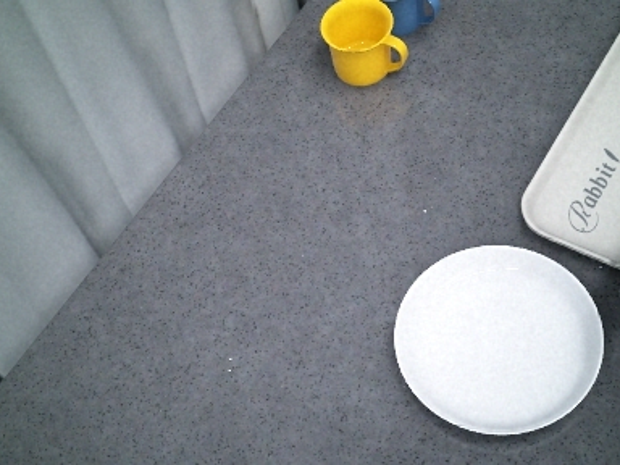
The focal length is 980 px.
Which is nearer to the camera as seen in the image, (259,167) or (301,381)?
(301,381)

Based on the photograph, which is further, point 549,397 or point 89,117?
point 89,117

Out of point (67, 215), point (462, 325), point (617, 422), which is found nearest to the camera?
point (617, 422)

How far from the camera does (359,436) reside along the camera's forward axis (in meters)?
0.870

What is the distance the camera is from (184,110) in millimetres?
1070

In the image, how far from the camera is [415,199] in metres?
0.986

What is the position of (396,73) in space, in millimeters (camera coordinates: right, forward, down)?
(94, 1070, -174)

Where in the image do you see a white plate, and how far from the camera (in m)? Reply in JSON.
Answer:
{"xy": [473, 307], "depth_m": 0.911}

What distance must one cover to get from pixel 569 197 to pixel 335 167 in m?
0.238

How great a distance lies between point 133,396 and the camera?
923 mm

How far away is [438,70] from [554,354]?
1.151 ft

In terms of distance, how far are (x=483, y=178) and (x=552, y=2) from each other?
0.803ft

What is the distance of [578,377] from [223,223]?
0.381 metres

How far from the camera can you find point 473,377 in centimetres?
87.7

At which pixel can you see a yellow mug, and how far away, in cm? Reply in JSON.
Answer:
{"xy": [370, 33], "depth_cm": 108.1}

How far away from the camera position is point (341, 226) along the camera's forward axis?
983 millimetres

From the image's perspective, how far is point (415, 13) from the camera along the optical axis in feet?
3.514

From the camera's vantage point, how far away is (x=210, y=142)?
106.0 cm

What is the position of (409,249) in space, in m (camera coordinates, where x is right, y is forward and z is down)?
(0.097, 0.958, 0.017)
